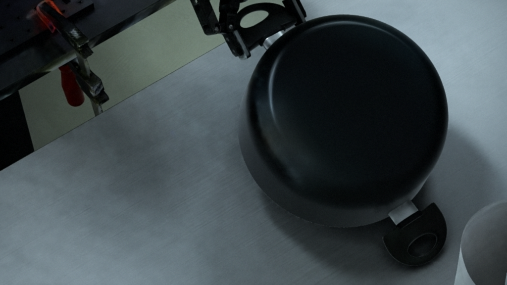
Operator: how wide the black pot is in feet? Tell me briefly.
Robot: roughly 0.8 ft
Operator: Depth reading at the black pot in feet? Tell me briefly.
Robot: Depth: 7.5 ft.
